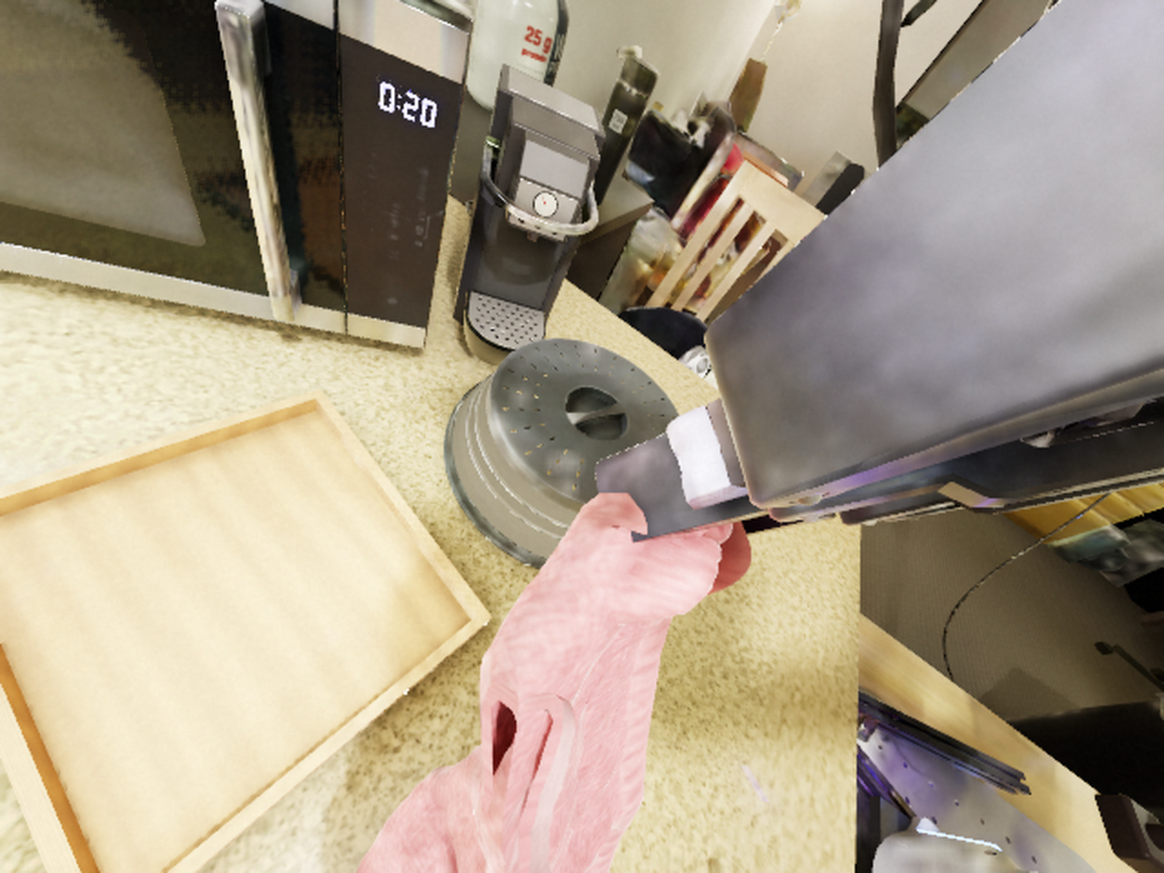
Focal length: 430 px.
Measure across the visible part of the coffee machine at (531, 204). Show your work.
True size: about 12.3 cm
Opposite edges: (475, 192), (598, 218)
Apparent size = sqrt((598 - 475)^2 + (218 - 192)^2) = 126 px
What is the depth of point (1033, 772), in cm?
64.8
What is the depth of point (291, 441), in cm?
35.9
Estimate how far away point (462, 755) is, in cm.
28.9
